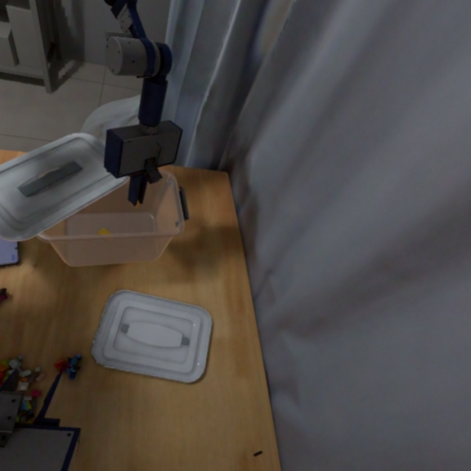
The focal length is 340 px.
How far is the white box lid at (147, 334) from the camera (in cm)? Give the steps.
True size ≈ 25.5 cm
Edge pixels: (98, 325), (208, 346)
Apparent size = sqrt((208 - 98)^2 + (346 - 325)^2) = 112 px
Depth = focal length * true size / apparent size = 340 * 25.5 / 112 = 77.4 cm
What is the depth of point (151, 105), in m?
0.615
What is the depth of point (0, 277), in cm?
76.8
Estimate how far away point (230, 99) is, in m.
0.895
